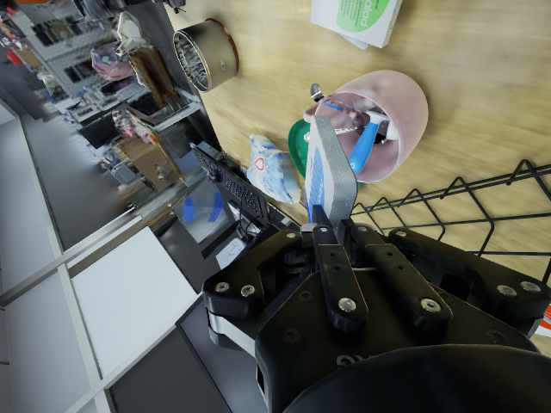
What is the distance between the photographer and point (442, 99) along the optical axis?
0.27 meters

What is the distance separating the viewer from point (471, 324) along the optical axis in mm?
73

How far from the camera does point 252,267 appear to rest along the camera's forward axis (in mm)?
98

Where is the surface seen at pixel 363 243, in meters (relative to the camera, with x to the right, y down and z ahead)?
(0.043, 0.018, 0.113)

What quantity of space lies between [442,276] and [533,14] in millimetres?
245

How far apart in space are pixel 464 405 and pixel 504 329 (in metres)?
0.06

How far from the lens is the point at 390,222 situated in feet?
1.53

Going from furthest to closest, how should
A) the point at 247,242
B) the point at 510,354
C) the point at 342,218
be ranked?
the point at 247,242
the point at 342,218
the point at 510,354

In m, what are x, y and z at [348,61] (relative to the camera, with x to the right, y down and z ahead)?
(0.102, -0.204, 0.325)

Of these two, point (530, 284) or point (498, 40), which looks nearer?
point (530, 284)

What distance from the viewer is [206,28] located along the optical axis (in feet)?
1.48

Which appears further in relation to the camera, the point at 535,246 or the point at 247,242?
the point at 247,242

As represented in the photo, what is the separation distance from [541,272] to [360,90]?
1.133ft

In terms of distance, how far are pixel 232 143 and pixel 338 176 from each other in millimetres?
730

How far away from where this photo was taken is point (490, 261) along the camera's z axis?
97mm

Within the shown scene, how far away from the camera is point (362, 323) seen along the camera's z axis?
0.227 feet

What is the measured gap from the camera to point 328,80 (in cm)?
36.8
